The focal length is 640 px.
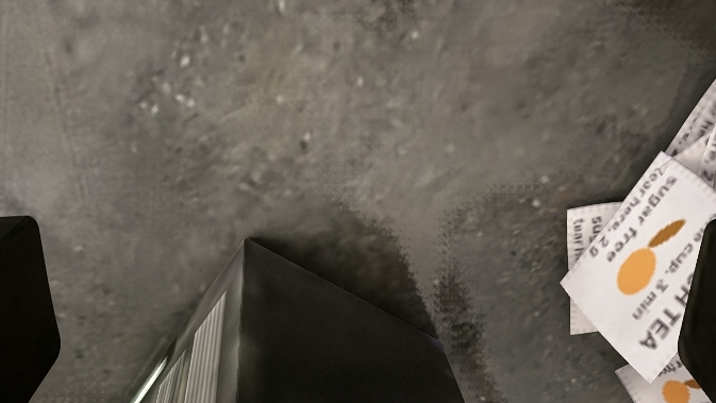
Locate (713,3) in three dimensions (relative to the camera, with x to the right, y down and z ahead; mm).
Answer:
(111, -62, 205)

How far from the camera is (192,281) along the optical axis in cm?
22.0

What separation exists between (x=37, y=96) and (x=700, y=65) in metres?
0.208

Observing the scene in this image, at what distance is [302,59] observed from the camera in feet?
0.636

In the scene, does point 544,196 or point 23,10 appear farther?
point 544,196

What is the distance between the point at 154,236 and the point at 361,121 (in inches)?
3.07

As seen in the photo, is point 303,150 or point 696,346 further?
point 303,150

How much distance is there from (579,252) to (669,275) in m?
0.038

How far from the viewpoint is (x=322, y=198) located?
0.214 metres

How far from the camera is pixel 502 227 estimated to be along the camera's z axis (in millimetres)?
229

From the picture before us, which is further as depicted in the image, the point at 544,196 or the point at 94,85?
the point at 544,196

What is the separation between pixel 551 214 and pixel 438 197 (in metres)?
0.042

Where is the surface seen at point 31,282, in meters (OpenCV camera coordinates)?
(-0.041, 0.010, 0.079)

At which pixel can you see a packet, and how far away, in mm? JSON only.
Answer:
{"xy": [673, 146], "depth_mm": 221}

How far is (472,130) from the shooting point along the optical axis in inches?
8.32

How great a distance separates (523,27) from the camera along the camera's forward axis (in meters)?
0.199

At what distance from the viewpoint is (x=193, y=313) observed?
0.730 feet

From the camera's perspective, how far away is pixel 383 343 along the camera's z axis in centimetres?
21.3
